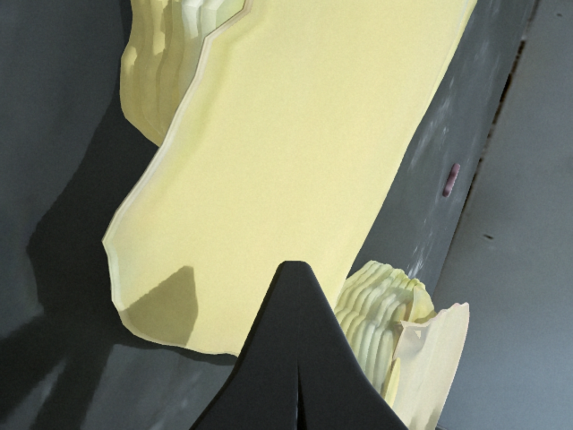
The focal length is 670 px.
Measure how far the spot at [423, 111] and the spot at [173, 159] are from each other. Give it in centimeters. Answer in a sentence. A string stretched from the spot at [423, 111] to the spot at [173, 159] would measure 13.7 centimetres.
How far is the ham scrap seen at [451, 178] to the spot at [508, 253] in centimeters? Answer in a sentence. The real-world distance between the ham scrap seen at [451, 178] and the spot at [508, 253] is approximately 22.8 centimetres.
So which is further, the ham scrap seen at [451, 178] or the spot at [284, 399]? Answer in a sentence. Comparing the spot at [284, 399] and the ham scrap seen at [451, 178], the more distant object is the ham scrap seen at [451, 178].
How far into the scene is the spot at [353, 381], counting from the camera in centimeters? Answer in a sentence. The range from the camera to the spot at [353, 381] is 7.3 centimetres.
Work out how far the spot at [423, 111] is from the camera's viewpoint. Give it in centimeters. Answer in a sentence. The spot at [423, 111] lies at roughly 22.4 centimetres from the camera.
